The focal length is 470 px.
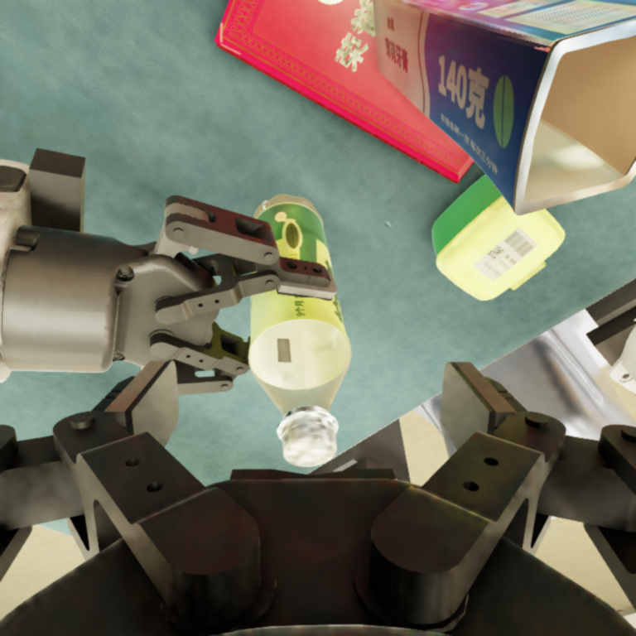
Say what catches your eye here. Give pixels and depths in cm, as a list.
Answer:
- lidded box [482, 238]: 36.5 cm
- clear plastic bottle [315, 340]: 25.4 cm

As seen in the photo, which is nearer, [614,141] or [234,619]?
[234,619]

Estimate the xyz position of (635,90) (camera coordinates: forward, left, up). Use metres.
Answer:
(0.157, -0.107, 0.077)

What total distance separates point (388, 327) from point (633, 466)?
42.3 cm

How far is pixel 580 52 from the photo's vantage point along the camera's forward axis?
0.181m

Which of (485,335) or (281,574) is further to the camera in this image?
(485,335)

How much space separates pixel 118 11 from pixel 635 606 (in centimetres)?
40.9

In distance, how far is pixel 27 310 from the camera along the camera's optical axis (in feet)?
0.691

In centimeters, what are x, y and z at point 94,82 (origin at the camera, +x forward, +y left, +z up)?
(35.3, 16.9, 17.9)

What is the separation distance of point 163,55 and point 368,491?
0.364 metres

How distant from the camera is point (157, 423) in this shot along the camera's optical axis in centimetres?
12.9

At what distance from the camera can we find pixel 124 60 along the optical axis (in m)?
0.344

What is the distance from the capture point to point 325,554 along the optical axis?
68 mm

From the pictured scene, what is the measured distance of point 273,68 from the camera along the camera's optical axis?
0.338 m

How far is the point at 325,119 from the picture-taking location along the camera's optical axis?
37.2cm

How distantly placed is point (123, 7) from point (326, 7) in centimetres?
14.1

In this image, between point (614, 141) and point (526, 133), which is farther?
point (614, 141)

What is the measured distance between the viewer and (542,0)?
175 millimetres
